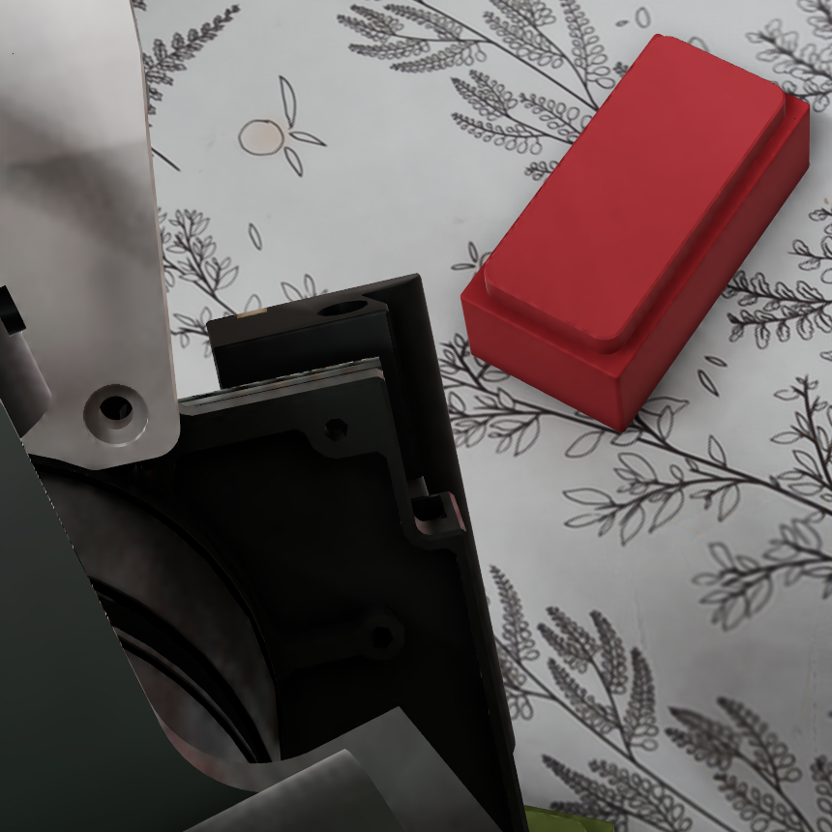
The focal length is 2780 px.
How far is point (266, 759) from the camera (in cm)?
24.4
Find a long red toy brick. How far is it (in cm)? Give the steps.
Position in the image: (627, 290)
Endpoints: (528, 383), (746, 70)
Size in pixels = sqrt((746 - 528)^2 + (383 - 70)^2) = 381 px
Real size ≈ 6.6 cm
Depth = focal length * real size / size in pixels = 2780 * 6.6 / 381 = 48.2 cm
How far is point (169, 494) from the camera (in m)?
0.285
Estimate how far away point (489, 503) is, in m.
0.470
